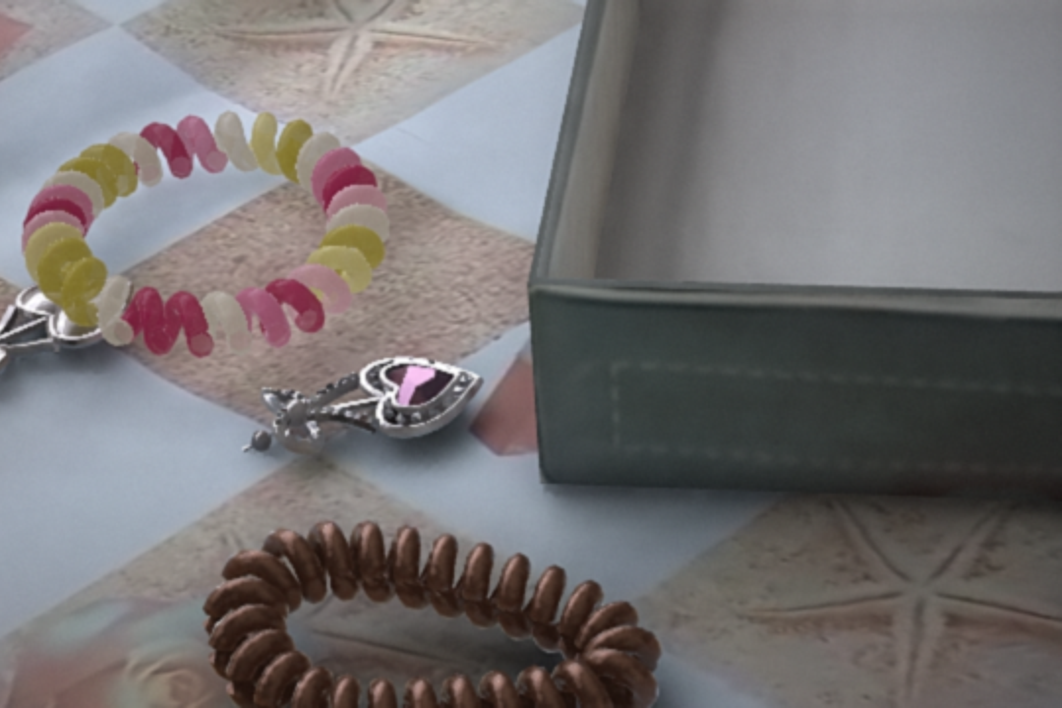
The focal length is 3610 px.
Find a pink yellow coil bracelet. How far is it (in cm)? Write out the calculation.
Pixel: (333, 187)
Opposite edges: (23, 255), (387, 216)
Span in pixels = sqrt((387 - 23)**2 + (255 - 216)**2) = 366 px
True span ~ 6.3 cm
Depth = focal length * true span / span in pixels = 3610 * 6.3 / 366 = 62.1 cm
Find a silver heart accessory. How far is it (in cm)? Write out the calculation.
Pixel: (406, 413)
Opposite edges: (273, 418), (481, 384)
Span in pixels = sqrt((481 - 273)**2 + (418 - 384)**2) = 211 px
True span ~ 3.5 cm
Depth = focal length * true span / span in pixels = 3610 * 3.5 / 211 = 59.9 cm
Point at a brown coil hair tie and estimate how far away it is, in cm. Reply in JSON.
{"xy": [583, 673], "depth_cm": 50.7}
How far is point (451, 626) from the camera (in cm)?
53.9
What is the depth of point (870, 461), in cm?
55.4
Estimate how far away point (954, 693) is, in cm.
51.8
